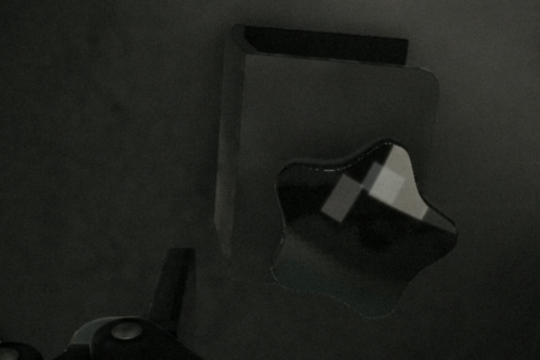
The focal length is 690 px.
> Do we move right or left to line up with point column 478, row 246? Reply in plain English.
Relative to the gripper, point column 478, row 246 is on the right.
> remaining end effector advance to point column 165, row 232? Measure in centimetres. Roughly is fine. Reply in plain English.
The gripper's remaining advance to be level with point column 165, row 232 is 15 centimetres.
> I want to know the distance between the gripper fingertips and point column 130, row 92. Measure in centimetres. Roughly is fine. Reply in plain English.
From the end effector fingertips to point column 130, row 92 it is 17 centimetres.
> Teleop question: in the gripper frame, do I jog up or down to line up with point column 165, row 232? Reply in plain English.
In the tool frame, pointing straight at point column 165, row 232 requires the gripper to move down.
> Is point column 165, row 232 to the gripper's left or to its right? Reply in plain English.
Point column 165, row 232 lies to the gripper's left.
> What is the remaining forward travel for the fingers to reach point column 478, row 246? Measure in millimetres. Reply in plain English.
Looking down the gripper's axis, the fingertips are behind point column 478, row 246 by 135 millimetres.
